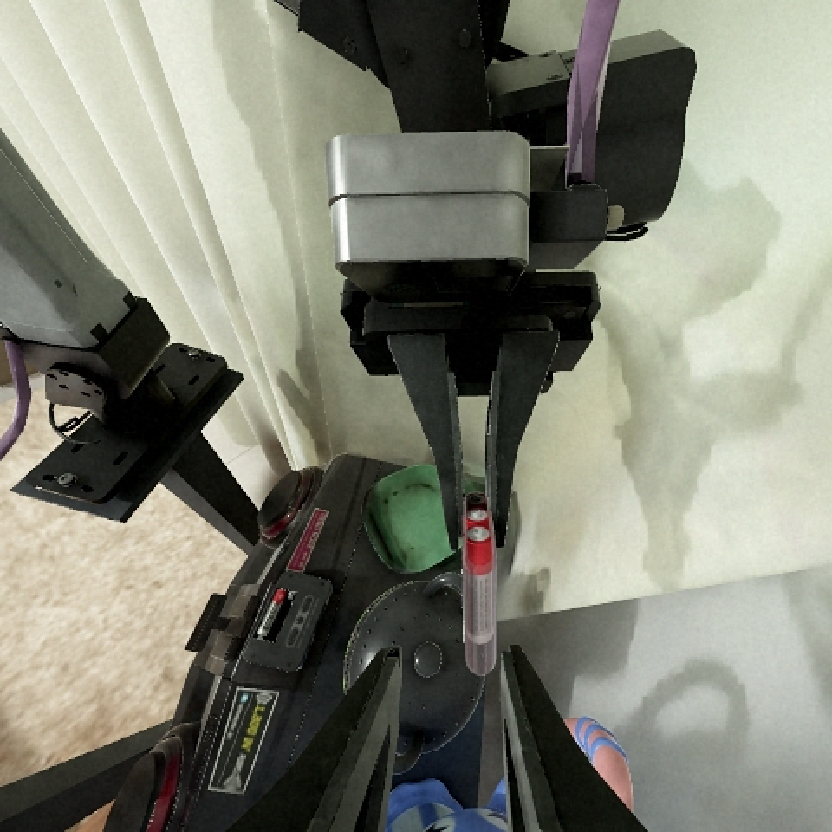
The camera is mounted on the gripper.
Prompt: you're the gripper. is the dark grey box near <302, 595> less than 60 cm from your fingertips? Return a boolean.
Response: True

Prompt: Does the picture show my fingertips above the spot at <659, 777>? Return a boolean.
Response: True.

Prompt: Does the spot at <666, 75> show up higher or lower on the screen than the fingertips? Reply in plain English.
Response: In the picture, the spot at <666, 75> appears higher than the fingertips.

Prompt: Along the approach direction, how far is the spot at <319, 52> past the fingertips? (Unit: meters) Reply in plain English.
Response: The axial distance from the jaws to the spot at <319, 52> is 0.157 m.

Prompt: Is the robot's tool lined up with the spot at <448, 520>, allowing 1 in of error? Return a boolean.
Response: True

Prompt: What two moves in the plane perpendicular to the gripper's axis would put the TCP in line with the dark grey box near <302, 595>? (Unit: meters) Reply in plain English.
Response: To center the dark grey box near <302, 595> on the tool axis, the gripper moves 0.181 m left and 0.206 m down.

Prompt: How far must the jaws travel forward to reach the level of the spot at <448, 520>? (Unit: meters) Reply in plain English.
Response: In the gripper's forward direction, the gap from the tips to the spot at <448, 520> measures 0.046 m.

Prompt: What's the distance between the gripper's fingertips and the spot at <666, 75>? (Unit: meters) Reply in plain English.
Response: Measured at the fingertips, my distance to the spot at <666, 75> is 0.220 m.

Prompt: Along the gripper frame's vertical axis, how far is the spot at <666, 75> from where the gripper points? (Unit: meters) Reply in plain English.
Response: The up/down move of the end effector in its own frame that lines it up with the spot at <666, 75> is 0.180 m up.

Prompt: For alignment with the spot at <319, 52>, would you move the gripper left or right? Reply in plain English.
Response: From the hand's current position, the spot at <319, 52> is to the left.

